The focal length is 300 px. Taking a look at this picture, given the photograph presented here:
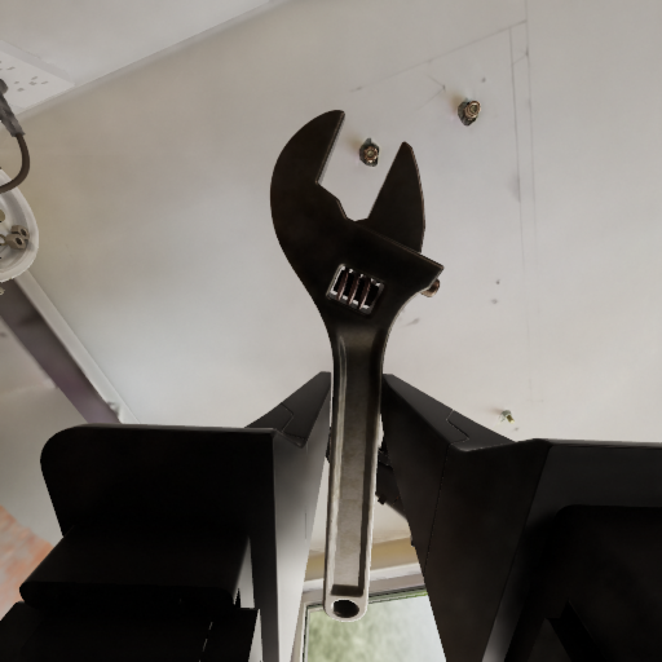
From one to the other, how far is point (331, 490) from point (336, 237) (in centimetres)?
9.4

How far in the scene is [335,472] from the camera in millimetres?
114

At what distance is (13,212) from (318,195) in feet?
1.610

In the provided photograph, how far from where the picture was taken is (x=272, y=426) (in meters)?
0.063

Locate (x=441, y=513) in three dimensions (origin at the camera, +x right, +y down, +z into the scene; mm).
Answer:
(22, 37, 61)

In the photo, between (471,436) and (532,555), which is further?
(471,436)

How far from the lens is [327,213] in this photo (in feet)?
0.271

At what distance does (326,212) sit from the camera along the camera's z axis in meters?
0.082

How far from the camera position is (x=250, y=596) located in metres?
0.042

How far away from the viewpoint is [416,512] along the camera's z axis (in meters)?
0.073

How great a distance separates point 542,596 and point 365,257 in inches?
2.94

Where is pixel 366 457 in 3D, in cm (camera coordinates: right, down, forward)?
(1.3, 4.7, 11.3)

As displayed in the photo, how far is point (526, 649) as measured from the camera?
1.70 inches

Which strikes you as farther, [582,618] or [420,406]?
[420,406]

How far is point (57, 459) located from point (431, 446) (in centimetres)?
6.3

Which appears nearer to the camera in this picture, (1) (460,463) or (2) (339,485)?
(1) (460,463)

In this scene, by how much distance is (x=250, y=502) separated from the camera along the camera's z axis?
0.039 m
